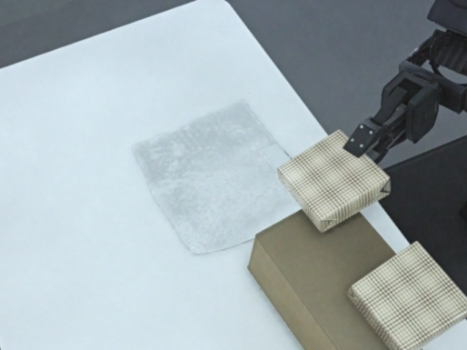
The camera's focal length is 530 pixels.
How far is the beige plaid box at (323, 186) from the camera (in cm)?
65.5
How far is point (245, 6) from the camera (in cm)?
224.7
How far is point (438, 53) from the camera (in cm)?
72.5
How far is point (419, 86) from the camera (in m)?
0.666
